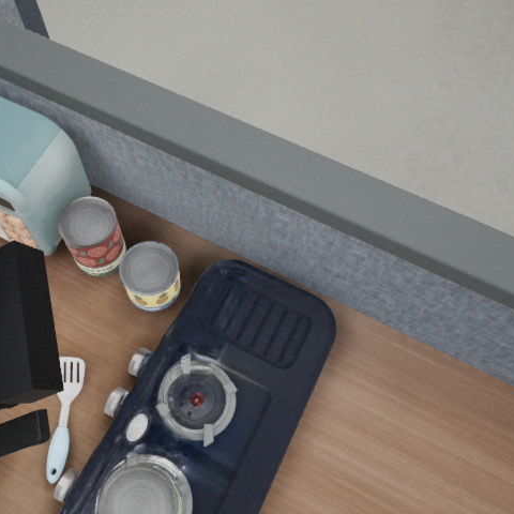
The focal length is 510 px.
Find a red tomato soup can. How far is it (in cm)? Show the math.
Position in the image: (87, 258)
Opposite edges: (78, 266), (124, 241)
Size in the image = √((124 - 78)² + (266 - 241)²) = 52 px
True size ≈ 6.0 cm
Depth = focal length × true size / size in the image = 510 × 6.0 / 52 = 58.8 cm
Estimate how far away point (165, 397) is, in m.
0.50
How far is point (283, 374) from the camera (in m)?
0.52
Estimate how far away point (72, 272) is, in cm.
60.7
